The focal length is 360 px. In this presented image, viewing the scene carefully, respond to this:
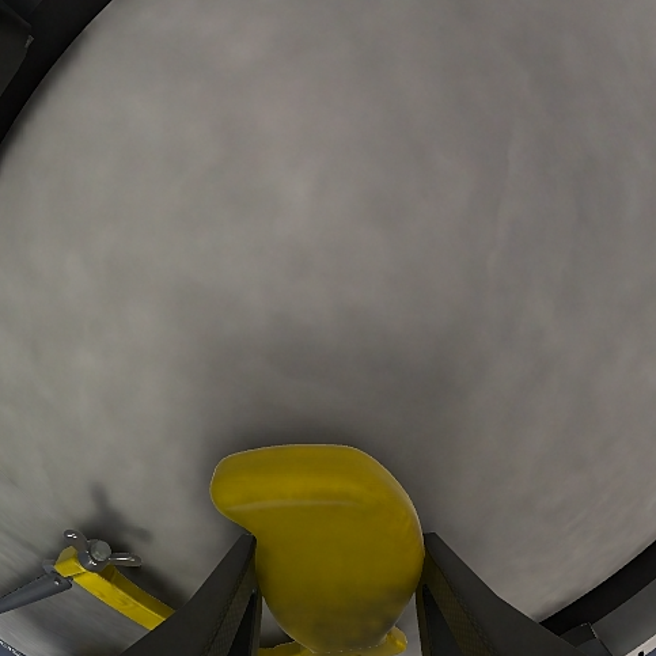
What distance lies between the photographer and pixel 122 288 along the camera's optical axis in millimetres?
70

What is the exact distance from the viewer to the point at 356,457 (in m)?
0.068

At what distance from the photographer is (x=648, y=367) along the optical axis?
0.076m

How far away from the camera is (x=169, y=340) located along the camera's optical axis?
7.4 cm

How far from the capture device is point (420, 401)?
3.07 inches

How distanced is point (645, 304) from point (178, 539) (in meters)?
0.153

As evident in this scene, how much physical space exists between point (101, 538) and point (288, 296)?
109 mm

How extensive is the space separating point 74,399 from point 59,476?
34 millimetres

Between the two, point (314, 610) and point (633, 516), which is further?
point (633, 516)

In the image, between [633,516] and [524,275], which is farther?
[633,516]

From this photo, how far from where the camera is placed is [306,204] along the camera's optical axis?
0.066 meters

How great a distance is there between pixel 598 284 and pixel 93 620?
255 millimetres

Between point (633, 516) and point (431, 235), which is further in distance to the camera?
point (633, 516)

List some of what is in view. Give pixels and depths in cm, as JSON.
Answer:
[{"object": "grey saw blade", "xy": [23, 598], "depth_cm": 9.3}]

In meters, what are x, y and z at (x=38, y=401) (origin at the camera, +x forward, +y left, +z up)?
(0.078, 0.083, -0.018)

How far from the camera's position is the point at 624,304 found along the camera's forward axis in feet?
0.233

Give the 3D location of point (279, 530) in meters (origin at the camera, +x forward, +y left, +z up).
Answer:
(0.062, 0.010, -0.039)

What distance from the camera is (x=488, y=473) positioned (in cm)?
8.4
